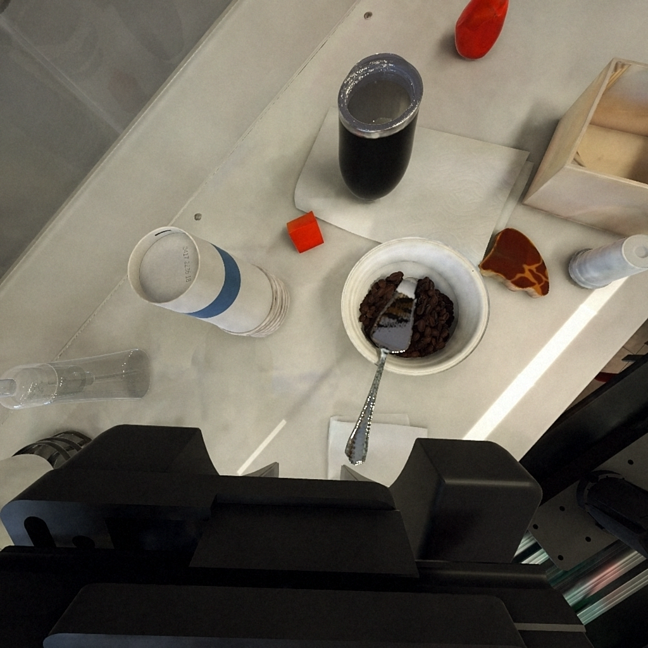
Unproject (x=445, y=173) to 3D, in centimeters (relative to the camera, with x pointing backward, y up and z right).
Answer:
(-30.9, 20.9, 17.0)

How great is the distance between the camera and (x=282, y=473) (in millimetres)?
301

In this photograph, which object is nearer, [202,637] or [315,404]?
[202,637]

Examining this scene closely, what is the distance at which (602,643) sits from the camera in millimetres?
302

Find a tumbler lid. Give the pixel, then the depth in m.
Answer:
(374, 92), 0.219 m

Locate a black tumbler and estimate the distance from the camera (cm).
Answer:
(369, 162), 24.2 cm

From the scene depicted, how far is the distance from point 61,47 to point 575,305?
0.602 metres

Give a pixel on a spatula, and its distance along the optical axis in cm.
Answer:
[400, 312], 27.4 cm

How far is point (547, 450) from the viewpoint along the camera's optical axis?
0.336 m

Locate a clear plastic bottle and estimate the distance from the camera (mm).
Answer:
[134,376], 320 mm

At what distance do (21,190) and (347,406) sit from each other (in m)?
0.447

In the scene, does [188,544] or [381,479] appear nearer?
[188,544]

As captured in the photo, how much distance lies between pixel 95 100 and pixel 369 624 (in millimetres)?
430

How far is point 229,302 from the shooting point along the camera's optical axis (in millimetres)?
196

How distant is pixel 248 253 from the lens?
0.346 m

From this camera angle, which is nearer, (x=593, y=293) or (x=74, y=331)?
(x=593, y=293)

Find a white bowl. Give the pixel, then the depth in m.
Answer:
(446, 269), 0.260 m

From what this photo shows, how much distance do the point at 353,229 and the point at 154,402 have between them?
39.9cm

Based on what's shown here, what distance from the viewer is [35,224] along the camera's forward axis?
0.266 m

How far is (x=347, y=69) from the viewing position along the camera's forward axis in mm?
357

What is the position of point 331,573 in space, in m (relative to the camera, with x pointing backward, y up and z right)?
(-0.028, -0.031, 0.001)

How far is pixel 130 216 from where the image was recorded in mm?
329
